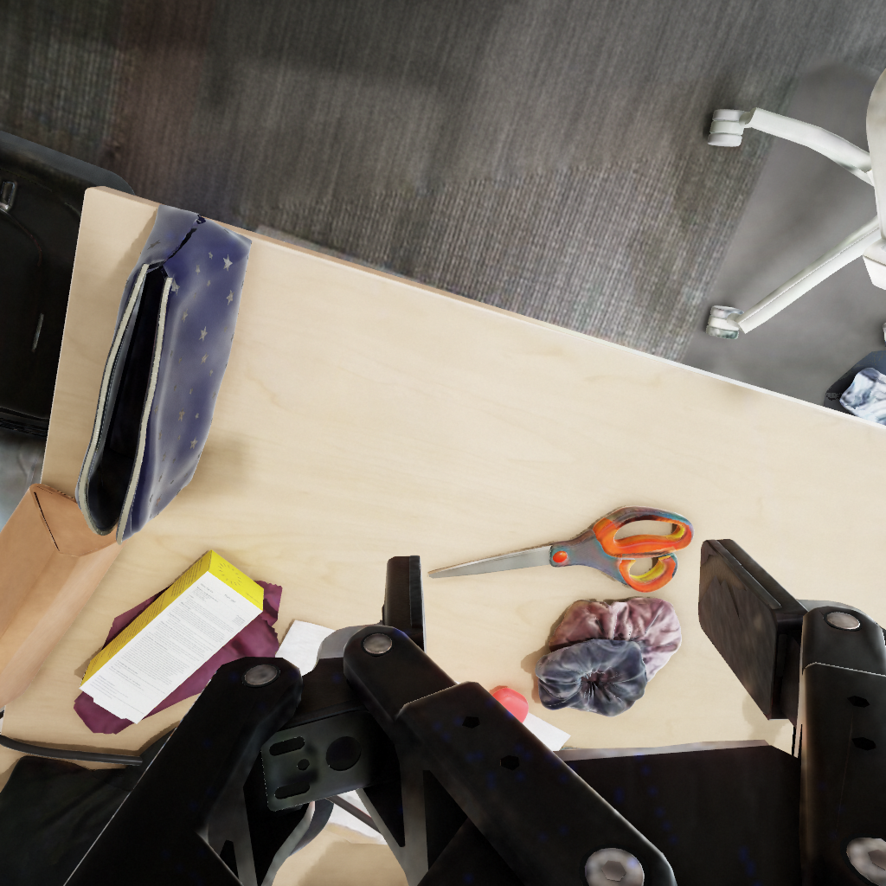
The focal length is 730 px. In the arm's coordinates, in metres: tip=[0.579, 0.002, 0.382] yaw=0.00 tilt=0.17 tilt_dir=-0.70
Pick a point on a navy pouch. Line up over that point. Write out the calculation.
Navy pouch: at (179, 321)
Going straight down, the gripper lands at: (397, 301)
Gap right in the picture ≈ -0.123 m
Gap up in the picture ≈ 0.015 m (measured in the arm's xy plane; from this camera angle, the point appears below the landing spot)
Picture right, in the arm's axes = (cos(yaw), sin(yaw)) = (cos(0.00), sin(0.00)) = (1.000, 0.000)
Picture up, in the arm's axes = (-sin(yaw), cos(yaw)) = (0.000, 1.000)
Move = gap right * picture right + gap up * picture up = -0.123 * (1.000, 0.000) + 0.015 * (0.000, 1.000) = (-0.123, 0.015) m
Goal = tip + move = (0.579, 0.002) + (-0.123, 0.015) = (0.456, 0.017) m
Length of the move = sqrt((-0.123)^2 + 0.015^2) = 0.124 m
Lined up to begin with (within 0.02 m)? 0.124 >= 0.02, so no
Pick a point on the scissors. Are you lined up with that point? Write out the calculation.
Scissors: at (591, 542)
Going straight down, the gripper lands at: (397, 301)
Gap right in the picture ≈ 0.141 m
Gap up in the picture ≈ -0.195 m
Picture right, in the arm's axes = (cos(yaw), sin(yaw)) = (cos(0.00), sin(0.00)) = (1.000, 0.000)
Picture up, in the arm's axes = (-sin(yaw), cos(yaw)) = (0.000, 1.000)
Move = gap right * picture right + gap up * picture up = 0.141 * (1.000, 0.000) + (-0.195) * (0.000, 1.000) = (0.141, -0.195) m
Goal = tip + move = (0.579, 0.002) + (0.141, -0.195) = (0.720, -0.193) m
Length of the move = sqrt(0.141^2 + (-0.195)^2) = 0.241 m
Lined up (within 0.02 m)? 0.241 >= 0.02, so no
